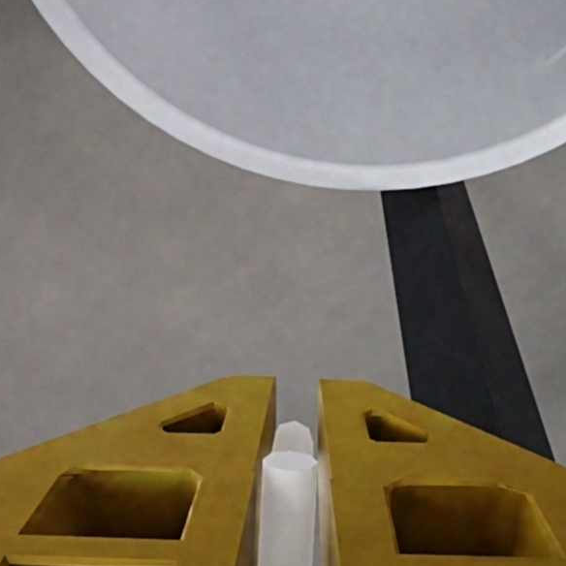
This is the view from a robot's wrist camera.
* **range the surface at <370, 176> to the surface at <467, 529>:** 49.9 cm.
* **lens-to-surface at <180, 93> distance:** 56.7 cm.
* **the surface at <565, 16> vs the surface at <467, 529> nearer:** The surface at <467, 529>.
* **the surface at <423, 455> z-depth:** 8.0 cm.
* **the surface at <367, 444> camera depth:** 8.2 cm.
* **deeper of the surface at <78, 554> and the surface at <370, 176>:** The surface at <370, 176>.
* **range the surface at <423, 455> to the surface at <565, 16>:** 60.0 cm.
